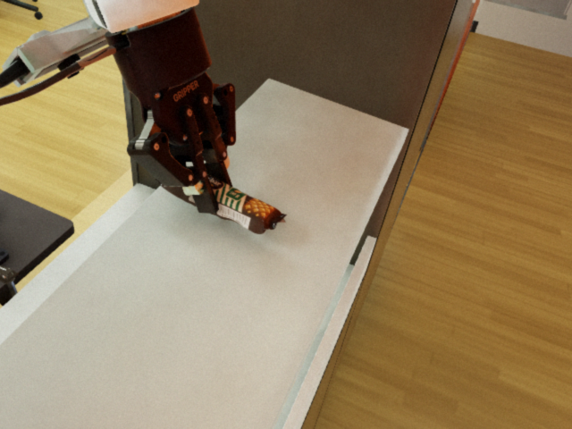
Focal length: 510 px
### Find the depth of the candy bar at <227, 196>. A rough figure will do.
Around 48 cm.

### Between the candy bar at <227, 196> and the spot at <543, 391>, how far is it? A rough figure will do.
Straight line: 197 cm.

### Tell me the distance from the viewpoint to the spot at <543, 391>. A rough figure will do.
Approximately 200 cm.

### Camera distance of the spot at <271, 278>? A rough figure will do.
47 cm or so.

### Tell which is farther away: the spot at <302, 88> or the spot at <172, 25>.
The spot at <302, 88> is more distant.

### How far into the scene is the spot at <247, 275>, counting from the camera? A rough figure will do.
Close to 46 cm.

